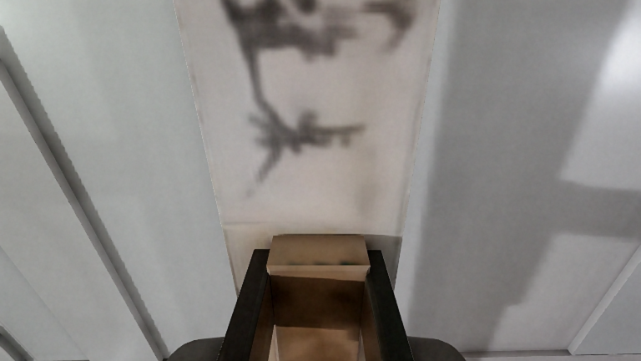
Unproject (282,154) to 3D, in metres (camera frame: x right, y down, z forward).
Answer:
(-0.011, -0.007, 0.077)

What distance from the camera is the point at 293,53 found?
0.065 metres

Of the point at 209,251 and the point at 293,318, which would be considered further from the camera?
the point at 209,251

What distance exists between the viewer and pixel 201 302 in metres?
0.194

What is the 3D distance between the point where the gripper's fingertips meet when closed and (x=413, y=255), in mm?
101

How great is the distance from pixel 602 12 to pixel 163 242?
0.785 ft

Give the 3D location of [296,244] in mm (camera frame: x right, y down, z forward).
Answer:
(-7, 20, 85)

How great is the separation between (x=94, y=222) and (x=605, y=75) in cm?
26.8

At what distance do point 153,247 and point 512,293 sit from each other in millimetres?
239

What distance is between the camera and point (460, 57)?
0.388 feet

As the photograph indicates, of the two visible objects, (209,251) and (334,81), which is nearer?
(334,81)

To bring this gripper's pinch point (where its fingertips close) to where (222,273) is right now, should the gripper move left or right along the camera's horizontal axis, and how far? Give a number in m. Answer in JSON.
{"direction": "left", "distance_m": 0.063}

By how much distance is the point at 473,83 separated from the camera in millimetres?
123

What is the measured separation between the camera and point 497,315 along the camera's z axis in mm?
203

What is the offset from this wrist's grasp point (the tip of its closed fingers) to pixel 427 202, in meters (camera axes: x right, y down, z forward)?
(0.060, -0.018, 0.061)

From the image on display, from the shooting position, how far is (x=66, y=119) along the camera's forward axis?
0.130m

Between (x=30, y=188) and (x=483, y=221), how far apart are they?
245mm

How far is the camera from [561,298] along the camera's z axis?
7.65 inches

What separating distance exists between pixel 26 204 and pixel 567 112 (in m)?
0.276

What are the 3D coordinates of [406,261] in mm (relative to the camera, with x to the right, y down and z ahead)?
(54, 51, 176)

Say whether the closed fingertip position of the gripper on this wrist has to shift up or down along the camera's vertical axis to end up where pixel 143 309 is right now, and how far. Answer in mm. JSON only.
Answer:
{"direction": "down", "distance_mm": 61}

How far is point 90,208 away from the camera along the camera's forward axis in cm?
15.5

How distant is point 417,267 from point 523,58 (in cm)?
12.7

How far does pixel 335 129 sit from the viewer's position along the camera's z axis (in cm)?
7.4

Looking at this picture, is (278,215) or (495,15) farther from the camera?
(495,15)

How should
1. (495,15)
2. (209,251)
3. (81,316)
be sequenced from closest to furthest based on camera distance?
(495,15)
(209,251)
(81,316)

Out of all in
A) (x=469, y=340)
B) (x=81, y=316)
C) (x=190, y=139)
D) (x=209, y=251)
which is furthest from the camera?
(x=469, y=340)
